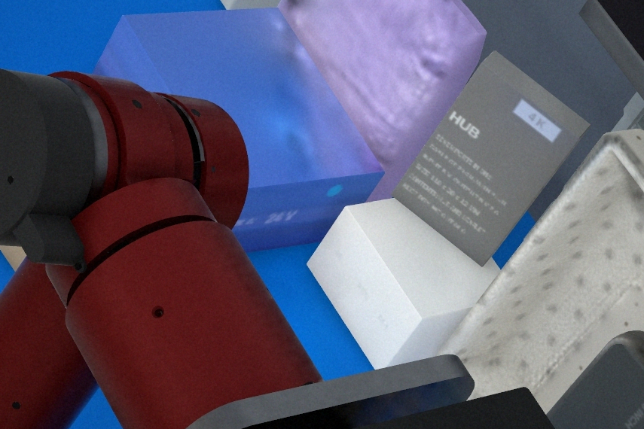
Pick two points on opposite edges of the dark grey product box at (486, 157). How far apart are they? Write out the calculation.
Physical size ≈ 11.6 cm
Edges: (440, 122), (537, 195)
Size in the image = √((537 − 440)² + (195 − 122)²) = 121 px
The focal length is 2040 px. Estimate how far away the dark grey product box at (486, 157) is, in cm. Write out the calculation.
Depth = focal length × physical size / size in the image = 2040 × 11.6 / 121 = 195.6 cm
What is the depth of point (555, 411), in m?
1.887
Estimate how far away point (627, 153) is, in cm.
178.4
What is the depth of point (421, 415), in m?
1.008
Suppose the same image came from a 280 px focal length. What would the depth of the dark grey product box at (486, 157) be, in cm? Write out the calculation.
Depth = focal length × physical size / size in the image = 280 × 11.6 / 121 = 26.8 cm
